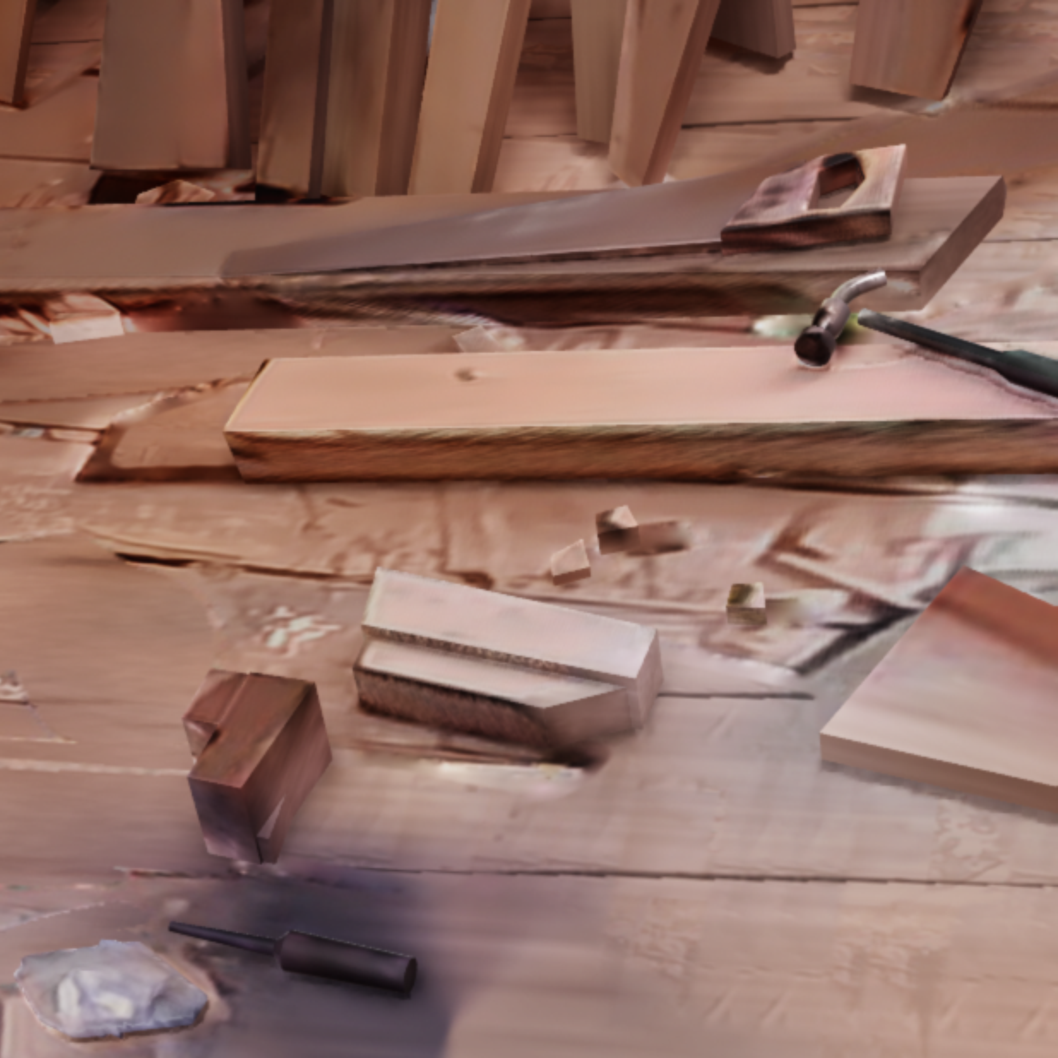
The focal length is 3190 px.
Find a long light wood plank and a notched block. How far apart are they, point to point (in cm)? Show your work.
Long light wood plank: at (661, 423), depth ≈ 263.6 cm
Notched block: at (266, 748), depth ≈ 244.6 cm
Gap in the image plane ≈ 43.2 cm
Depth gap = 263.6 - 244.6 = 19.0 cm
Straight-line distance = sqrt(gap in the image plane^2 + depth gap^2) = sqrt(43.2^2 + 19.0^2) = 47.2 cm
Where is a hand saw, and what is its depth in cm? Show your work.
Pixel: (791, 213)
Edge pixels: (268, 275), (901, 189)
Span in pixels = sqrt((901 - 268)^2 + (275 - 189)^2) = 639 px
Physical span ≈ 55.7 cm
Depth = focal length * physical span / span in pixels = 3190 * 55.7 / 639 = 278.1 cm
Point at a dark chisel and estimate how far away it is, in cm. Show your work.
Pixel: (386, 968)
Edge pixels: (167, 926), (415, 975)
Span in pixels = sqrt((415 - 167)^2 + (975 - 926)^2) = 253 px
Physical span ≈ 20.1 cm
Depth = focal length * physical span / span in pixels = 3190 * 20.1 / 253 = 253.4 cm
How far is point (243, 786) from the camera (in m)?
2.428
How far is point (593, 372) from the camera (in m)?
2.695
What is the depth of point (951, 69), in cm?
289.5
